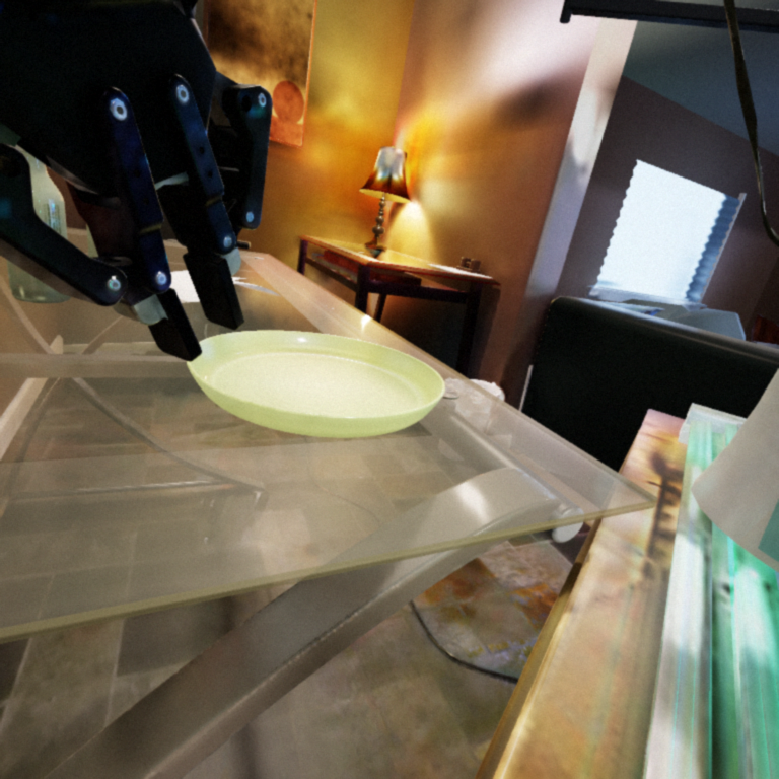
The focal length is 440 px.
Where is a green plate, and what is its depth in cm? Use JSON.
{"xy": [265, 386], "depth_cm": 31.2}
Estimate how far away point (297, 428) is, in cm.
24.9
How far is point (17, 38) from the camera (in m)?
0.116
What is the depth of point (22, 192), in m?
0.125
